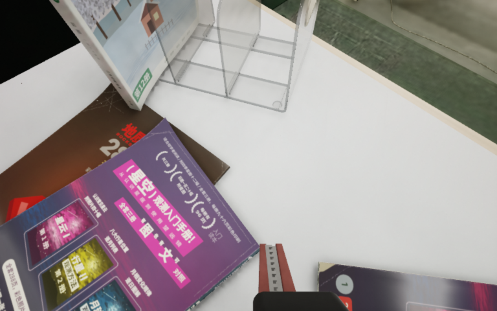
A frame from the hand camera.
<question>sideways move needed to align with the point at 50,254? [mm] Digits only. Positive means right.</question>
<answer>-207</answer>
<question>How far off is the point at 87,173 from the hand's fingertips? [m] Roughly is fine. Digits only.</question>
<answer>0.24</answer>
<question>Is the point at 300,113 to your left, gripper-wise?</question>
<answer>No</answer>
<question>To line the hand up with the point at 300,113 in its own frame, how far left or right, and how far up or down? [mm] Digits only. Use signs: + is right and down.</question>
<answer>[55, -57]</answer>
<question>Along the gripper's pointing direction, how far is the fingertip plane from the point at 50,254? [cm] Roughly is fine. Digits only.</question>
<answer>8</answer>
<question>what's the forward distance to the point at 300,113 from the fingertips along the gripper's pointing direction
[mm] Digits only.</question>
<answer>201</answer>
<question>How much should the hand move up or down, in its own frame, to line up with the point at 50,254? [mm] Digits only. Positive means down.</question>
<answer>63</answer>
